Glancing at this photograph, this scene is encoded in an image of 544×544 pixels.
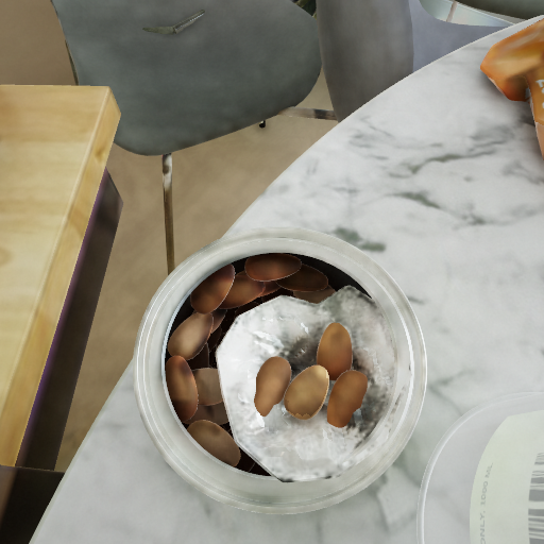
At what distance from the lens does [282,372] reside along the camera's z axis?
13.2 cm

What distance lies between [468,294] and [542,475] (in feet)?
0.351

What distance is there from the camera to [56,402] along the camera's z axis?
0.270 m

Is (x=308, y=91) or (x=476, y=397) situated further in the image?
(x=308, y=91)

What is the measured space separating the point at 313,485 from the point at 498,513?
1.94 inches

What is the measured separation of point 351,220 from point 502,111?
0.125m

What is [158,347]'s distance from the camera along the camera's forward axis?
0.129 meters

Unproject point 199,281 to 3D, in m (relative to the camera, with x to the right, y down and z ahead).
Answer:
(-0.024, 0.003, 0.140)

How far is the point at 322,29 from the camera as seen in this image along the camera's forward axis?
0.453m

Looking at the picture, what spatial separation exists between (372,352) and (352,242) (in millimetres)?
88

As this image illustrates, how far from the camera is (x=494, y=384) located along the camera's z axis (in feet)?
0.582

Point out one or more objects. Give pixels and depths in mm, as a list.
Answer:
- crumpled foil (239,352): 136 mm
- almond (199,334): 140 mm
- can (186,464): 114 mm

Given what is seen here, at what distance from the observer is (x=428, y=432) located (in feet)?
0.553

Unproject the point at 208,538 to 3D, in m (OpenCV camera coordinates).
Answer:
(-0.023, 0.096, 0.153)

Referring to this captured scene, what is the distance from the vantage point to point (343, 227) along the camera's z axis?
0.216 meters

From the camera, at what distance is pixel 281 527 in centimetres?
15.4

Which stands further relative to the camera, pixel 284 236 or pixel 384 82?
pixel 384 82

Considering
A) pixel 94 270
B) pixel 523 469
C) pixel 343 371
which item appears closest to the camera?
pixel 523 469
